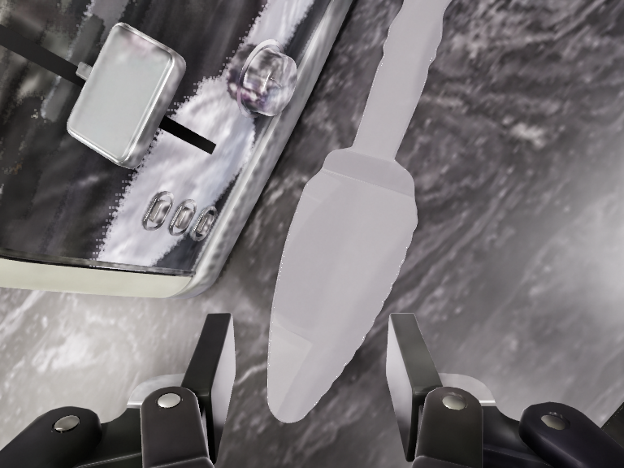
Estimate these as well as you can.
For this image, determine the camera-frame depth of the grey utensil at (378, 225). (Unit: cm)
About 25.4 centimetres.

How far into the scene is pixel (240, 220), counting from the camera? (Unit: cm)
About 25.8 centimetres.

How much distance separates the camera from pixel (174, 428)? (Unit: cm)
About 10.4 centimetres.

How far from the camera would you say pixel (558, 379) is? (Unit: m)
About 0.229 metres.

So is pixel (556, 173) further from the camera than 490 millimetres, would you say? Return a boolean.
False

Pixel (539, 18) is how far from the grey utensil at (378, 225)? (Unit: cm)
About 12.0 centimetres.

